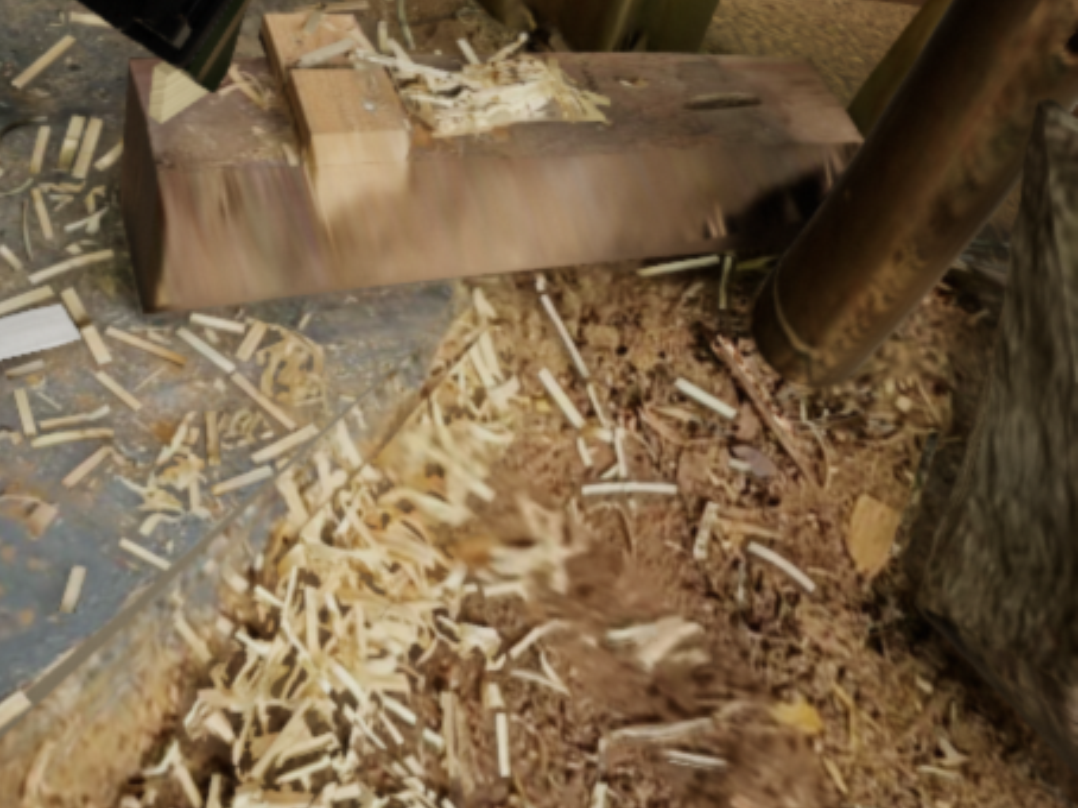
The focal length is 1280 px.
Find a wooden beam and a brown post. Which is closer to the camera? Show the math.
Wooden beam: pixel (288, 188), depth ≈ 62.0 cm
Brown post: pixel (1019, 39), depth ≈ 54.4 cm
Depths: 54.4 < 62.0
Answer: brown post
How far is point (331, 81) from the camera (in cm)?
61.7
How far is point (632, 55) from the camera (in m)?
0.731
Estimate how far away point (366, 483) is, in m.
0.671
